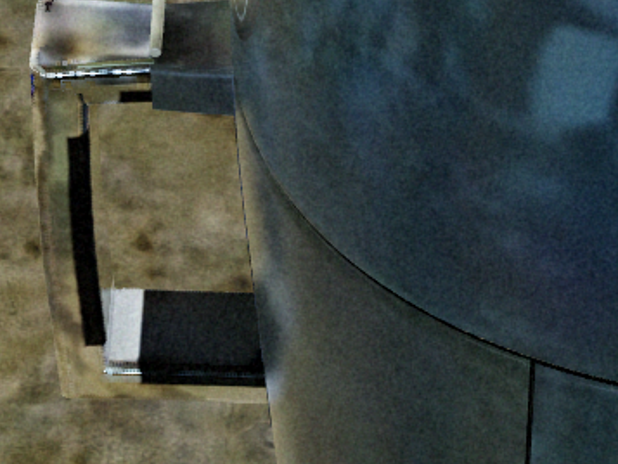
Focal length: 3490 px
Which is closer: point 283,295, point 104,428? point 283,295
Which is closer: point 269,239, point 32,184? point 269,239
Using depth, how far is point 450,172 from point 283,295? 9.0cm
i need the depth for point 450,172 74.4cm
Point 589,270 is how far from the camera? 74.0cm
